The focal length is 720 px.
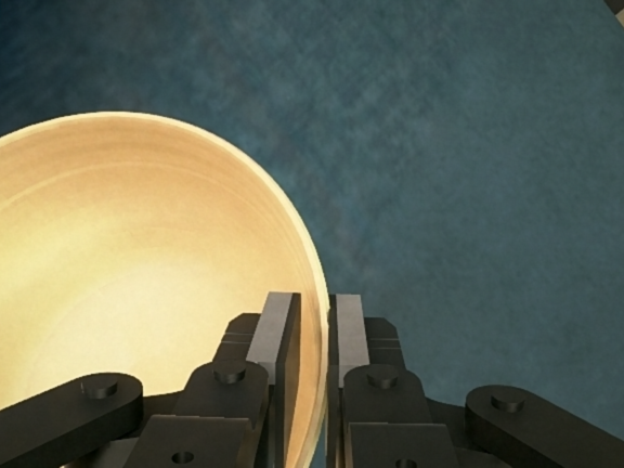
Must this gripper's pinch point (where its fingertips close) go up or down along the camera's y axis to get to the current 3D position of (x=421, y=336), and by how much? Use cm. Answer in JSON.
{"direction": "down", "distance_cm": 2.8}

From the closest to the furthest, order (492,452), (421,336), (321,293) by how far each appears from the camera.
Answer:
(492,452) → (321,293) → (421,336)

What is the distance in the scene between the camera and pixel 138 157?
181 mm

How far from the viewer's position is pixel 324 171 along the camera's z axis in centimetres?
37.1

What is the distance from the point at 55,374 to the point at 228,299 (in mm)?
52

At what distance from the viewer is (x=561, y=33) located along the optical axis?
1.293ft

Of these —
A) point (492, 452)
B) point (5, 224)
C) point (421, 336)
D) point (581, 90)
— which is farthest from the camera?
point (581, 90)

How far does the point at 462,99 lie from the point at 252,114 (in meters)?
0.112

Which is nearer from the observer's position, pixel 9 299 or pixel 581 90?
pixel 9 299

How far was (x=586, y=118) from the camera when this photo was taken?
39.0 centimetres

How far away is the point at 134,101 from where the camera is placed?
36.6 centimetres

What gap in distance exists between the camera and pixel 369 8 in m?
0.384

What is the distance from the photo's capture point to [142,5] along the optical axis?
1.219 feet

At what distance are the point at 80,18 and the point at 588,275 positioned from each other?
0.294 m

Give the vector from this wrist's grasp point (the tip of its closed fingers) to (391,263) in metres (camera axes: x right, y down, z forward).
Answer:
(0.041, -0.009, 0.219)

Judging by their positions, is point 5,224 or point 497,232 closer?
point 5,224

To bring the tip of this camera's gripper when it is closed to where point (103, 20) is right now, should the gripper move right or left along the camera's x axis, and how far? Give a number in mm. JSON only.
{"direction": "left", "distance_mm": 105}

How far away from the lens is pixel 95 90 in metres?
0.364

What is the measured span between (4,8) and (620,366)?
36.4 centimetres

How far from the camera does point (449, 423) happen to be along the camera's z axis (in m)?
0.109

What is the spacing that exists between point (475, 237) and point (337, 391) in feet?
0.885

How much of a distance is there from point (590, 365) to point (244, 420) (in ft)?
1.073

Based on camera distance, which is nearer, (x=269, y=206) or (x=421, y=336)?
(x=269, y=206)

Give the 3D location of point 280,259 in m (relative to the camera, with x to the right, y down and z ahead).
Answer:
(-0.008, 0.006, 0.175)

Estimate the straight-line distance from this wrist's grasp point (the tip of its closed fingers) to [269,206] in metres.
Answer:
0.033

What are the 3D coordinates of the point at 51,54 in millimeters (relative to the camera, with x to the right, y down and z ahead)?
(-130, -89, 364)

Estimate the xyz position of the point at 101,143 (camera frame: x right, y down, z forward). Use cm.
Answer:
(-5.2, -2.2, 17.9)
